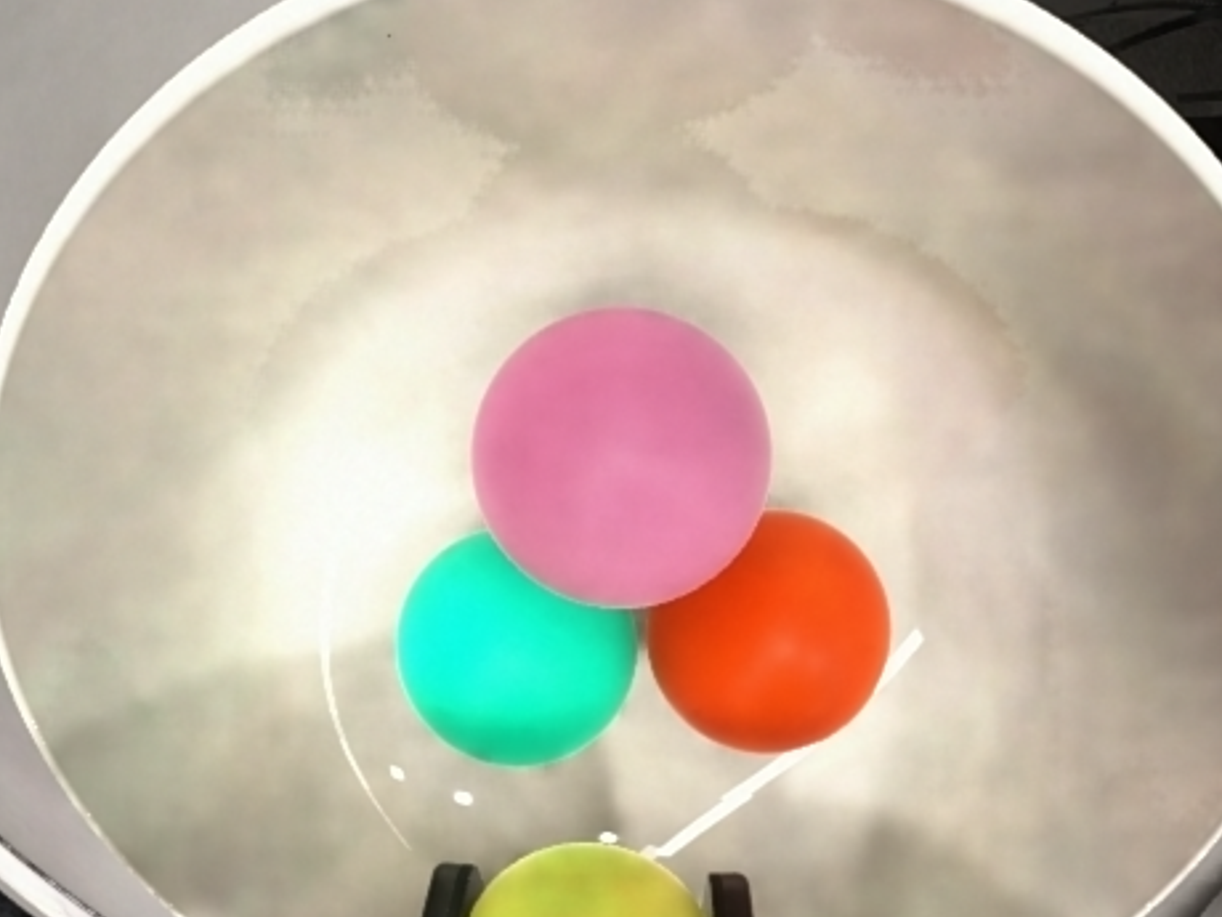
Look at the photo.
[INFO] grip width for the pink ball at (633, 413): 4 cm
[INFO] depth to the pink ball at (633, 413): 7 cm
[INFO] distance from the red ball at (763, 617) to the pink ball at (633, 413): 3 cm
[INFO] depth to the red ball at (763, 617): 8 cm
